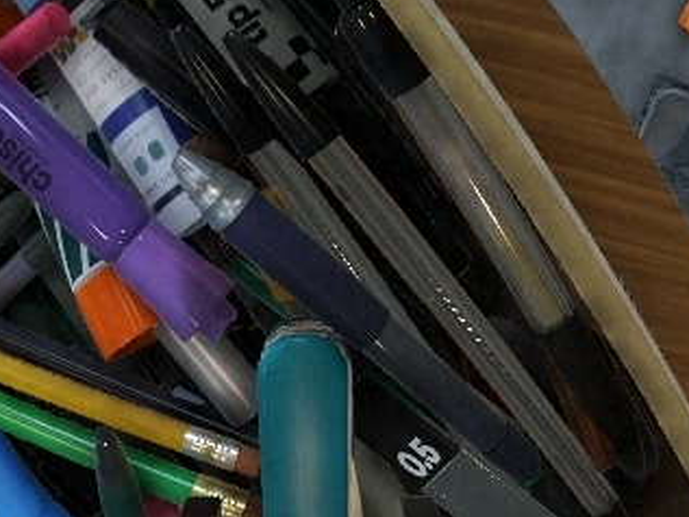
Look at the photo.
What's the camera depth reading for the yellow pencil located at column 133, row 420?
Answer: 7.6 inches
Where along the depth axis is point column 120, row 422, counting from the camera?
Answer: 7.6 inches
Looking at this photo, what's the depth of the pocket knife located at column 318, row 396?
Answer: 6.5 inches
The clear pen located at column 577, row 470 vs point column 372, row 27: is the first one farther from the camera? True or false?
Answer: true
